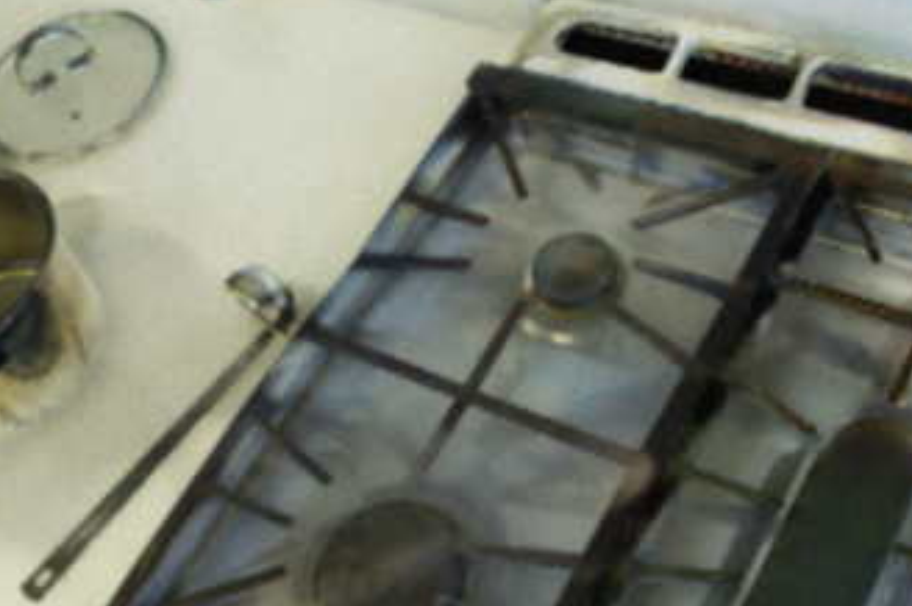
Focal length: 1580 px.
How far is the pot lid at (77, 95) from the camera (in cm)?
133.1
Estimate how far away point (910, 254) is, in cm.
104.0
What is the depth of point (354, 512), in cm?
103.2
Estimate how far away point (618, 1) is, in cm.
120.1
